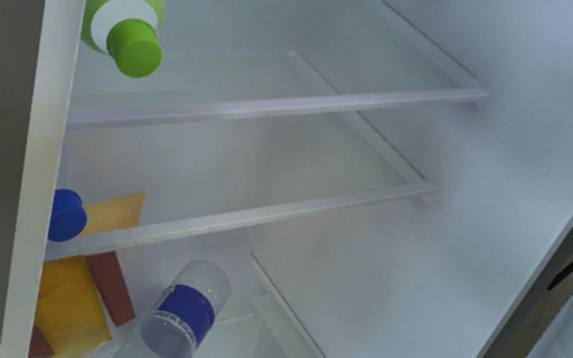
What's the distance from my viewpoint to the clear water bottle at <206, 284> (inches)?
35.0
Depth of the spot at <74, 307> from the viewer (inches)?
31.1
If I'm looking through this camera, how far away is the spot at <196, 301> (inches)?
33.9
